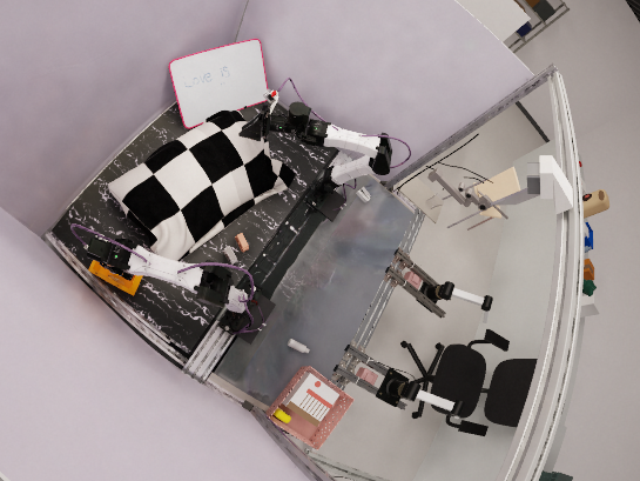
(1) Find the depth of the whiteboard at (201,98). I need it in centimeters. Leave out the unit.
Solution: 114.1
(2) distance from camera to the spot at pixel (123,431), in centimeters? Leave out the unit.
Solution: 28.4
(3) What distance is the spot at pixel (274,376) from the camera at, in centimeters? Leave out the unit.
Solution: 109.1
(4) If I'm looking through this camera, how far away is the spot at pixel (86,375), in centimeters? Leave out the unit.
Solution: 34.2
(5) Please tell me whether the spot at pixel (281,227) or the spot at pixel (331,25) is farther from the camera.
Solution: spot at pixel (281,227)
(6) How far is the spot at pixel (242,241) from where the picture was taken, in centimeters? Leave out the unit.
Solution: 113.1
(7) What distance is there between the whiteboard at (201,98) and the spot at pixel (331,25), in centimeters? Leave out the unit.
Solution: 60.0
(8) What's the depth to the spot at pixel (430,59), in centimeters? Leave out the unit.
Solution: 87.9
